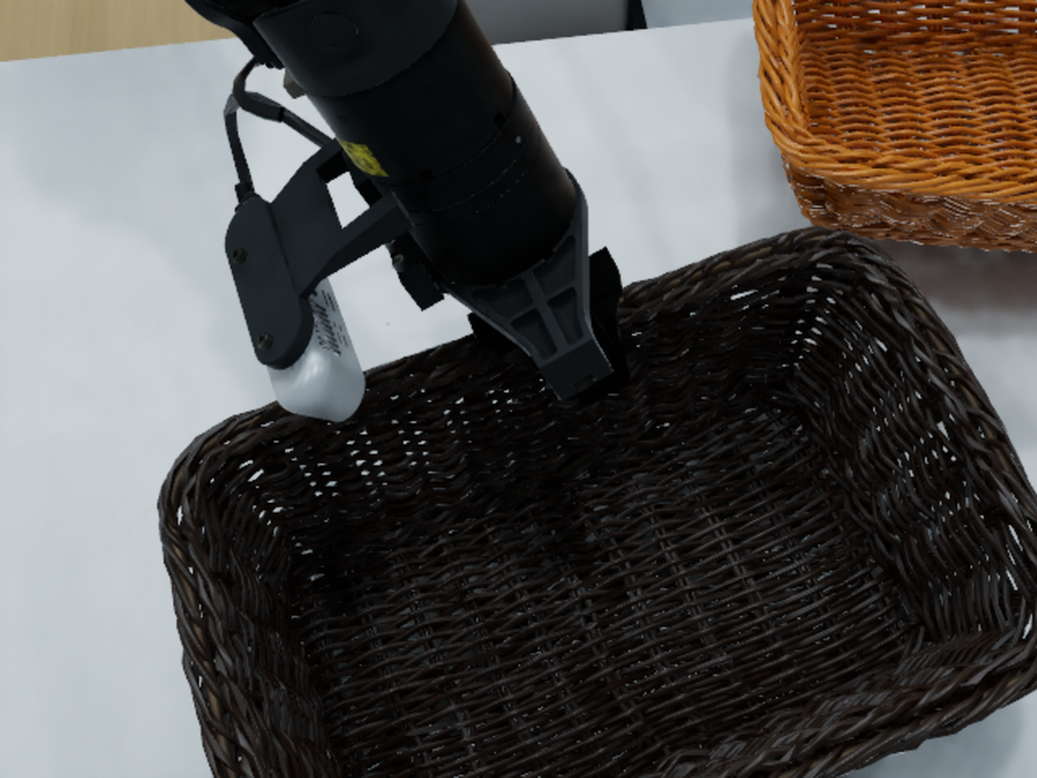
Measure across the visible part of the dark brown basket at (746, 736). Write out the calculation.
True span ~ 30.0 cm
Edge pixels: (194, 705), (1010, 439)
Span in the image = sqrt((1010 - 194)**2 + (705 - 439)**2) = 858 px
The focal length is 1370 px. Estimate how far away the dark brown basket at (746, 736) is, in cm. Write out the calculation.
Distance = focal length * true span / span in the image = 1370 * 30.0 / 858 = 47.9 cm
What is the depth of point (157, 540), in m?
0.58
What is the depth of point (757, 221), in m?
0.68
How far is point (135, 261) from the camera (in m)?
0.66
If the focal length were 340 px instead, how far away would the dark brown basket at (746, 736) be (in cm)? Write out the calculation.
Distance = focal length * true span / span in the image = 340 * 30.0 / 858 = 11.9 cm
